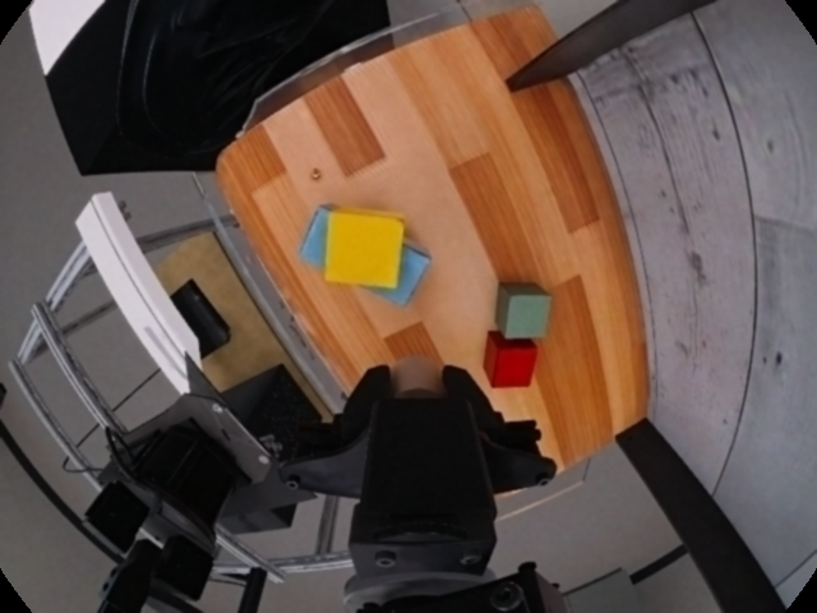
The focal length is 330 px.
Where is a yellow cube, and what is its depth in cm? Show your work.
Position in the image: (352, 231)
Edge pixels: (327, 243), (400, 251)
Span in pixels = √((400 − 327)² + (251 − 243)²) = 73 px
True span ≈ 2.9 cm
Distance = focal length × true span / span in pixels = 330 × 2.9 / 73 = 13.1 cm
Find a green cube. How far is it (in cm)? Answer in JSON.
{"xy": [532, 312], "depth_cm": 20.1}
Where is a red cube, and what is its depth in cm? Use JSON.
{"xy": [504, 364], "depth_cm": 21.2}
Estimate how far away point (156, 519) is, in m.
0.177
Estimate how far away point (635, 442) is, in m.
0.260
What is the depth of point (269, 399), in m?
0.554
